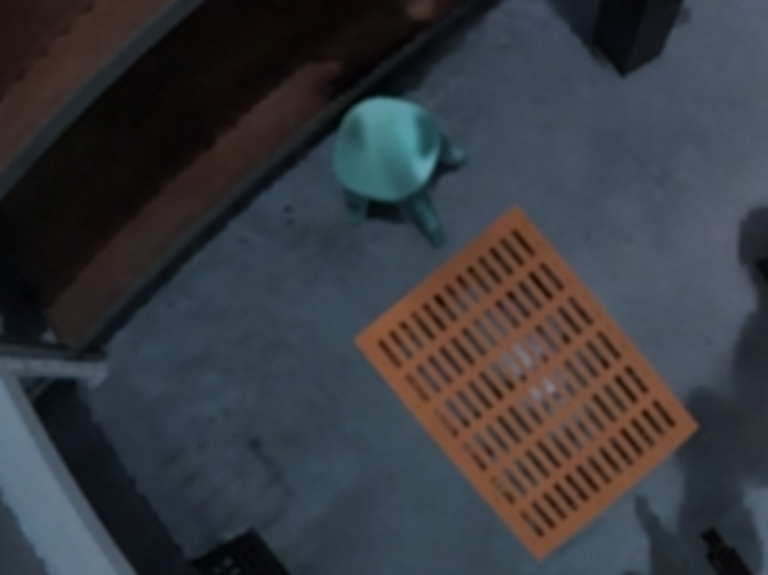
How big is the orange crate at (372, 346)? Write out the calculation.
Physical size ≈ 46.0 cm
Edges: (434, 272), (620, 495)
Size in the image = √((620 − 434)² + (495 − 272)²) = 290 px
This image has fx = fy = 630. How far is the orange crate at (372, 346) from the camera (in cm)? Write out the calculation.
Distance from the camera = focal length × physical size / size in the image = 630 × 46.0 / 290 = 99.9 cm
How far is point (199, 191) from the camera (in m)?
1.249
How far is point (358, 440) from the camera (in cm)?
125.7
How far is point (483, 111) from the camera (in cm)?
132.5
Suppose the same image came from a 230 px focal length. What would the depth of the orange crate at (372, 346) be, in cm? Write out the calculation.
Distance from the camera = focal length × physical size / size in the image = 230 × 46.0 / 290 = 36.5 cm
